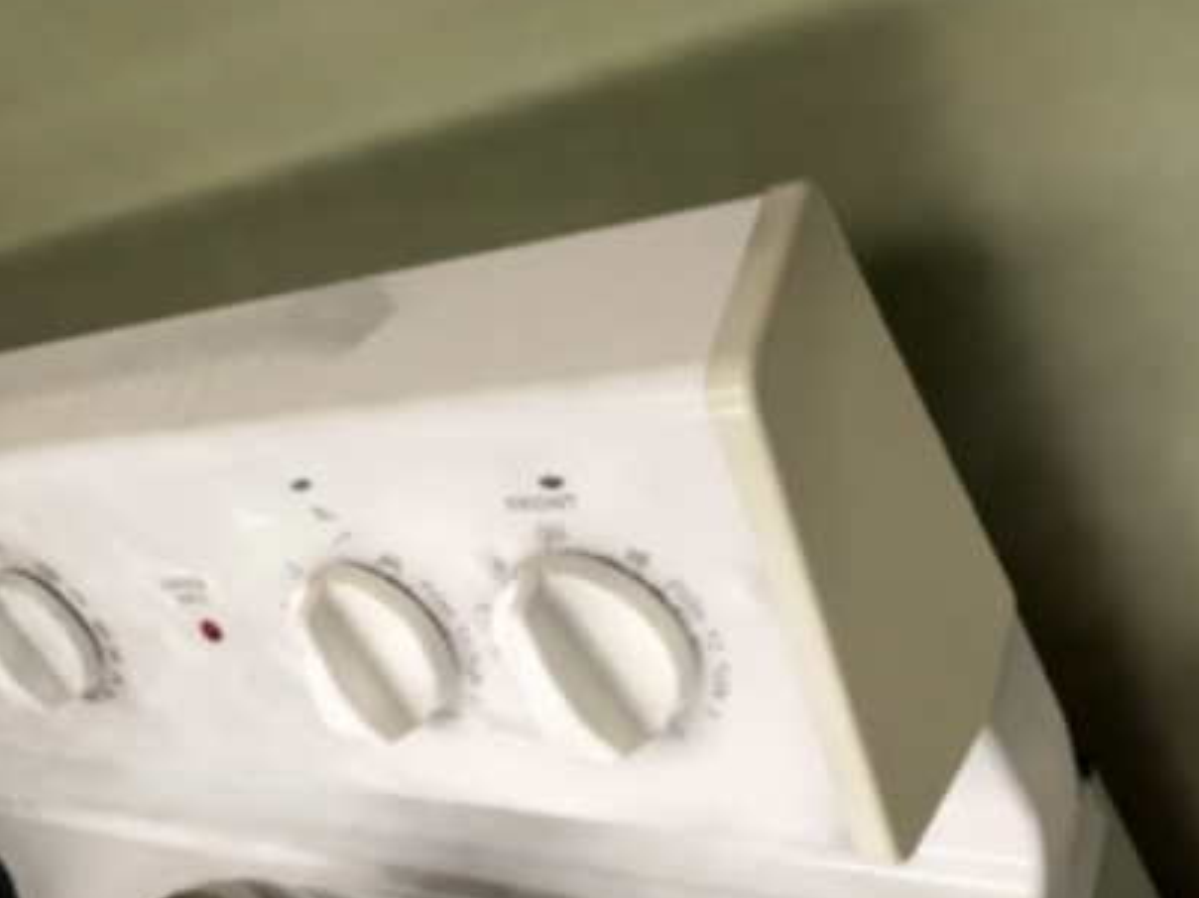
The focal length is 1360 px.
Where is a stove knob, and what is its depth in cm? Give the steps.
Pixel: (602, 619)
Edges: (543, 553), (646, 743)
Span in pixels = √((646 - 543)² + (743 - 553)²) = 216 px
Actual span ≈ 5.2 cm
Depth = focal length × actual span / span in pixels = 1360 × 5.2 / 216 = 32.7 cm
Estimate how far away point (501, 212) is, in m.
0.44
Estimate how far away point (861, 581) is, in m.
0.30
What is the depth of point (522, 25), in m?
0.38
